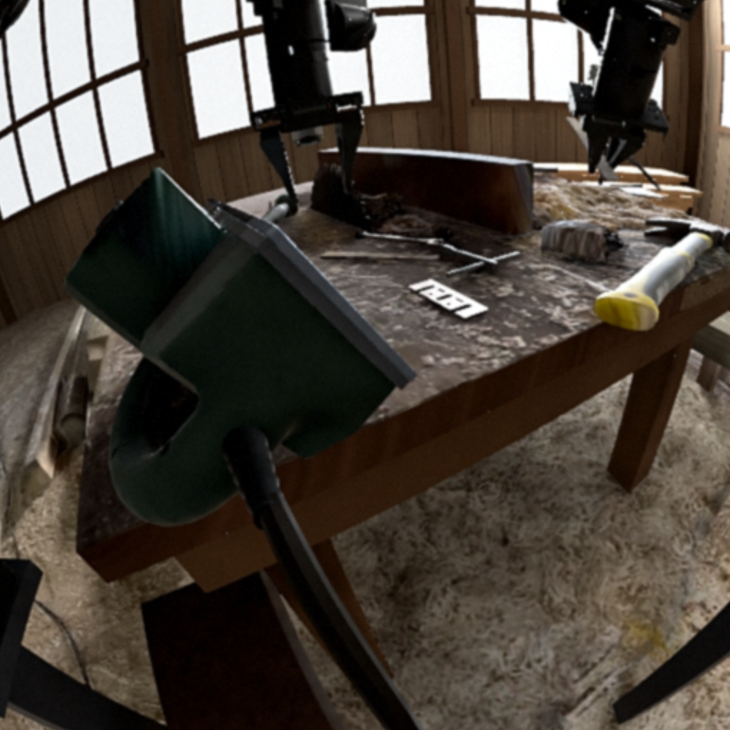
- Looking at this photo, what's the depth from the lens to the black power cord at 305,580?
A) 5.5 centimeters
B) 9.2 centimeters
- B)
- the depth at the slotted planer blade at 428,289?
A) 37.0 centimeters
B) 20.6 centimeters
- A)
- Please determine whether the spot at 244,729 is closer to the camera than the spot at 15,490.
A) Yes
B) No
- A)
